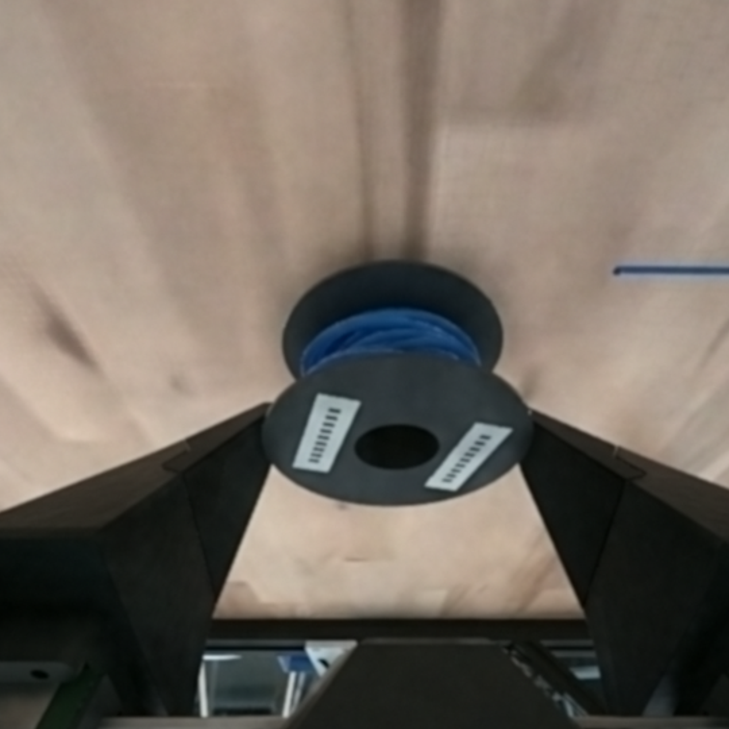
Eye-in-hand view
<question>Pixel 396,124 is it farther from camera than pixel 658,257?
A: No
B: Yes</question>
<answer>A</answer>
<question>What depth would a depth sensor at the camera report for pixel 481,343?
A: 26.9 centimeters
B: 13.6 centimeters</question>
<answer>B</answer>
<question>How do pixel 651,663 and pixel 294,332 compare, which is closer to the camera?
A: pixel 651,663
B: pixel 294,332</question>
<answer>A</answer>
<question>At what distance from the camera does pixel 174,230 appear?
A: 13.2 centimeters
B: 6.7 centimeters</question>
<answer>A</answer>
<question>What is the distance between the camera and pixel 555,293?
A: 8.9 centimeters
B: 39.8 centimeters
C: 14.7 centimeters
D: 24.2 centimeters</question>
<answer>C</answer>
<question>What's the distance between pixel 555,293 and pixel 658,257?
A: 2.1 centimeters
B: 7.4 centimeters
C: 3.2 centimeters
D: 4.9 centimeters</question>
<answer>C</answer>
